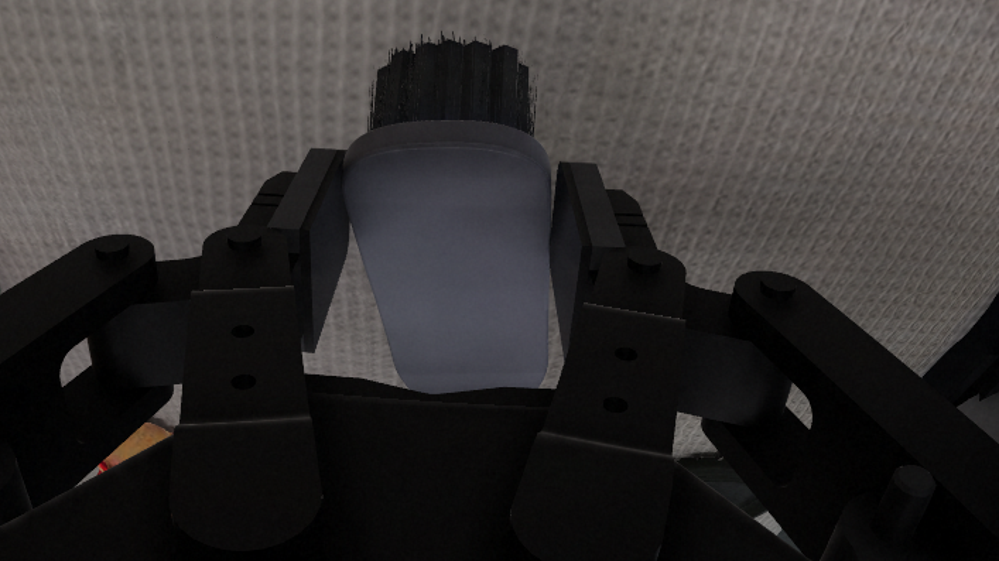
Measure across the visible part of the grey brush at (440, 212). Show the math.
Real span ≈ 3.8 cm
Edge pixels: (347, 212), (551, 212)
Span in the image = 551 − 347 = 204 px
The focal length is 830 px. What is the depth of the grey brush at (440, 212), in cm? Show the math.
Depth = focal length × real span ÷ span in the image = 830 × 3.8 ÷ 204 = 15.5 cm
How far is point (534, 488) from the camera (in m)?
0.062
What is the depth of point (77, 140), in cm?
32.0
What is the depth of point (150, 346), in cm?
10.9
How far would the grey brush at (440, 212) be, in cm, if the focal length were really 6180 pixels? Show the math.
Depth = focal length × real span ÷ span in the image = 6180 × 3.8 ÷ 204 = 115.1 cm
